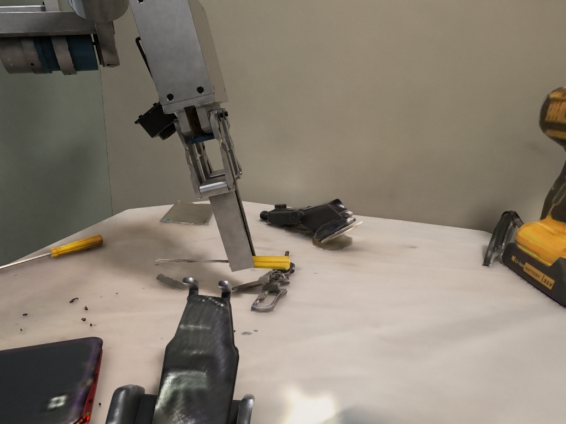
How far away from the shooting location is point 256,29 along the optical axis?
632 mm

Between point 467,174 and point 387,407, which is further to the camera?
point 467,174

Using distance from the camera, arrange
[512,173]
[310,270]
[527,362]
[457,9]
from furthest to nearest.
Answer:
[512,173], [457,9], [310,270], [527,362]

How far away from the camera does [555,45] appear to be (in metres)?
0.54

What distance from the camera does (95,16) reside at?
1.366ft

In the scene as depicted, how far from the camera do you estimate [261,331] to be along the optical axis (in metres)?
0.32

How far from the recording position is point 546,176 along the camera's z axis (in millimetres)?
596

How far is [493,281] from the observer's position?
1.435 feet

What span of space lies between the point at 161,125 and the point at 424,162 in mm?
473

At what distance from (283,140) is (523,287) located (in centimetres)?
43.1

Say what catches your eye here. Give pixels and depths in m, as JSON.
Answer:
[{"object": "grey rectangular panel", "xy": [188, 209], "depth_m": 0.609}, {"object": "black phone holder", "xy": [195, 359], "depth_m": 0.226}, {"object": "yellow screwdriver", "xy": [258, 264], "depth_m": 0.350}]

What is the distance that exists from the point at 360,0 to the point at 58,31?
43.3 centimetres

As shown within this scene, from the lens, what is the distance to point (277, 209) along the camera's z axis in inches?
21.84

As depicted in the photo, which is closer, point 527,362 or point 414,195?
point 527,362

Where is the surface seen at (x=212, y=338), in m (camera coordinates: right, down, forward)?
(-0.044, 0.079, 0.231)

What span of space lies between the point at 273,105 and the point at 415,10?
26.8cm

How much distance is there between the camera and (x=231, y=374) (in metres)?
0.22

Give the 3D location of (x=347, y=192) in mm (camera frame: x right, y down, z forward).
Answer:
(119, -36, 678)
